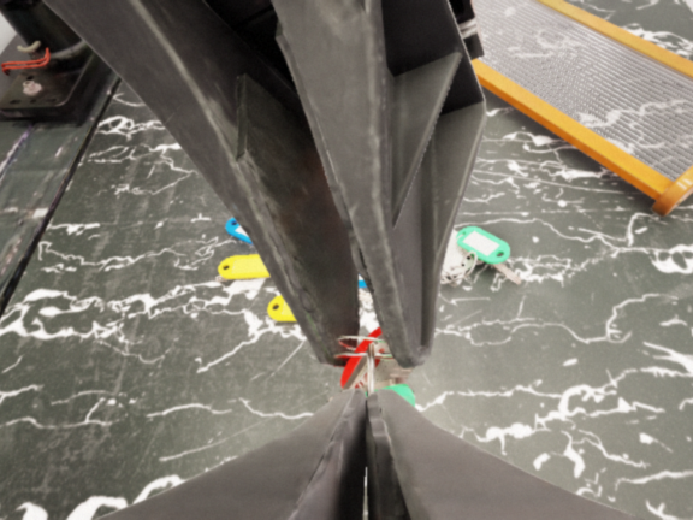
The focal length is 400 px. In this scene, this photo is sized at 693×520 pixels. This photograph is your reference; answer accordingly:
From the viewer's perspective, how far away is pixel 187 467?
0.253 metres

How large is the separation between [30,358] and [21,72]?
1.112 feet

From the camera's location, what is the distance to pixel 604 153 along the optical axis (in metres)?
0.327

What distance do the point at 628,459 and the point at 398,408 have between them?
250 mm

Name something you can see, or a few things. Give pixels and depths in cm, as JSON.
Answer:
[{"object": "brown wooden rack", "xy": [644, 122], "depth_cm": 34.9}]

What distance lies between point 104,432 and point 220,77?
0.865ft

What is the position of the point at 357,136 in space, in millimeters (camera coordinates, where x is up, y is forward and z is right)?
(23, 74, 2)

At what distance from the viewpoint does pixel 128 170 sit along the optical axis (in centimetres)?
39.8

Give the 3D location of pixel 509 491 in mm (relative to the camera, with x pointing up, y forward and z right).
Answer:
(-17, 28, 12)

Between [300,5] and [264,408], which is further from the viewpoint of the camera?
[264,408]

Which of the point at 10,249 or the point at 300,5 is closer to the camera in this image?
the point at 300,5

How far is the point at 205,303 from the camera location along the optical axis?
313 mm

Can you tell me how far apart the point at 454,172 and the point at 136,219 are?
33.0 centimetres

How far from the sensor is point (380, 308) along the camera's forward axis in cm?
8.8

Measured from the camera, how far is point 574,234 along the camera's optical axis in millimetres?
317

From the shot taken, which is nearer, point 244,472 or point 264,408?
point 244,472

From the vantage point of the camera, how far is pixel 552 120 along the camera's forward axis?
35.4 centimetres

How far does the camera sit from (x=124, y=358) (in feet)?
0.968
